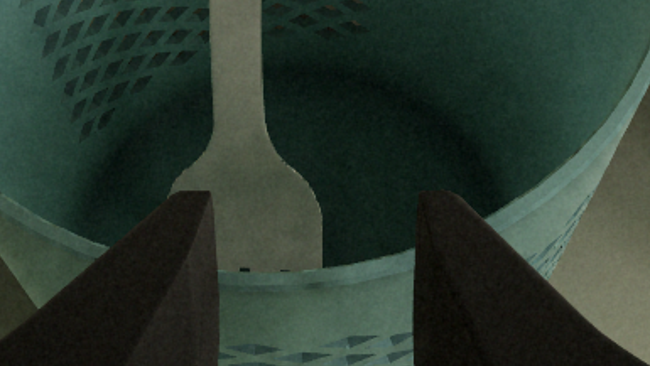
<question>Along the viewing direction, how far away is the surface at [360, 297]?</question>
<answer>5 inches</answer>
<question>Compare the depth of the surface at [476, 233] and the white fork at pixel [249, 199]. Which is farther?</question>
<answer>The white fork at pixel [249, 199]</answer>
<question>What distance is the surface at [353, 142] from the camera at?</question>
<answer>10 inches</answer>
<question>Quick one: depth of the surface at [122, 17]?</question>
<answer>9 inches</answer>
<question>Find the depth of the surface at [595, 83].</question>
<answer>7 inches</answer>
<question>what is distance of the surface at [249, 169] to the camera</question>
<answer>8 inches</answer>
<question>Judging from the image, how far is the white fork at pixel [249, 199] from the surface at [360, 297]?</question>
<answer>3 inches</answer>
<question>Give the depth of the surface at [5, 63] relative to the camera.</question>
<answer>8 inches</answer>
